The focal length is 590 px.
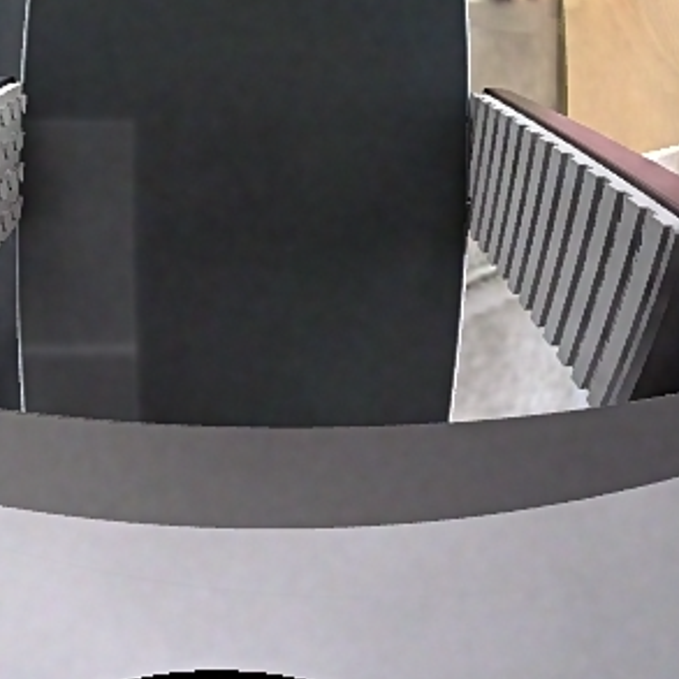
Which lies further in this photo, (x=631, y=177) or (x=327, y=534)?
(x=631, y=177)

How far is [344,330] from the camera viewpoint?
95mm

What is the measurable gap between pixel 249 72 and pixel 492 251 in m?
0.046

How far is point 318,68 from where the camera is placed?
0.275ft

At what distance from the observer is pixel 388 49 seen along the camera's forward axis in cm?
8.5

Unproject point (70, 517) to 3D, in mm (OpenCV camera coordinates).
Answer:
(-9, 7, 18)

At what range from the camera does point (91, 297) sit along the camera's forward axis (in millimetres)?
88

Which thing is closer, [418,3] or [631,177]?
[631,177]

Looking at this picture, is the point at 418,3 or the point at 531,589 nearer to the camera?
the point at 531,589

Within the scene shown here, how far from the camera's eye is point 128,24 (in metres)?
0.077

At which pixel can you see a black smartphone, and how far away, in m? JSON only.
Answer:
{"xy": [281, 66], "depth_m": 0.083}

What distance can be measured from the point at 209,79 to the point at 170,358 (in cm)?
4.4

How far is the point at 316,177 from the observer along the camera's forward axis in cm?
8.8

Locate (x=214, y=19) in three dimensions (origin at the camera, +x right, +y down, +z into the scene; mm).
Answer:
(-18, -48, 79)

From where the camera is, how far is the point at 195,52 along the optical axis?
80 mm

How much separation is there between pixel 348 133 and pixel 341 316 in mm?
29

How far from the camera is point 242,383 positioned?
0.312 feet

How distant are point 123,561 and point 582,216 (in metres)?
0.059
